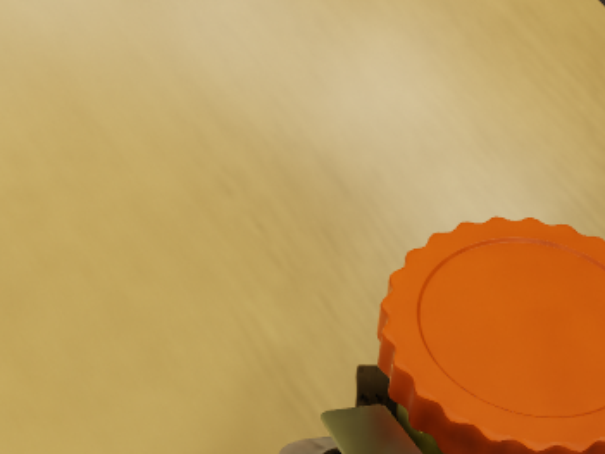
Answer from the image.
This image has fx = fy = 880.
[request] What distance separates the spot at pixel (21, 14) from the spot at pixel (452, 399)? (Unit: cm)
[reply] Roughly 28.3 cm.
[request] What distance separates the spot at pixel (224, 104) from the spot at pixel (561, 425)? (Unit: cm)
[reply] Roughly 23.9 cm.
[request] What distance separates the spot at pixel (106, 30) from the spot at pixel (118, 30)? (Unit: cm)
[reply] Roughly 0.5 cm.
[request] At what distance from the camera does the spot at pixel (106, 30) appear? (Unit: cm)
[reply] Roughly 35.3 cm.
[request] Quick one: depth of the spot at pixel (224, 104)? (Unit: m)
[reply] Roughly 0.340 m.
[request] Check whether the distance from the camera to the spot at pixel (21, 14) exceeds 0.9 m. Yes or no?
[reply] No.
